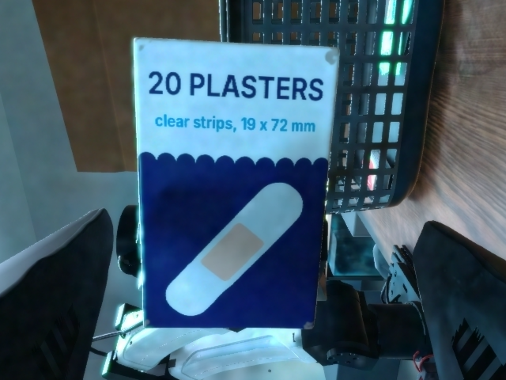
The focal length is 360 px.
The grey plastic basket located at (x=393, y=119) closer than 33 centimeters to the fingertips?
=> no
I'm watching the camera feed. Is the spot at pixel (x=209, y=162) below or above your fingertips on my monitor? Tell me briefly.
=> The spot at pixel (x=209, y=162) appears above the fingertips in the picture.
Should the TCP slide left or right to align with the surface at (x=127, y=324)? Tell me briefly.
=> The surface at (x=127, y=324) lies to the gripper's left.
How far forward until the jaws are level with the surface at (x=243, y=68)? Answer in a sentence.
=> The surface at (x=243, y=68) lies ahead of the gripper tips, along the gripper axis, by 3.7 centimeters.
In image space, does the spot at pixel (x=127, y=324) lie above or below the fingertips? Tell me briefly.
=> In the picture, the spot at pixel (x=127, y=324) is below the fingertips.
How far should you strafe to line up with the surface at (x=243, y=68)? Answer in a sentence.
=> Lining my fingers up with the surface at (x=243, y=68) takes a sideways move of 0.8 centimeters to the left.
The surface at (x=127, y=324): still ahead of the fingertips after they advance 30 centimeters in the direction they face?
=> no
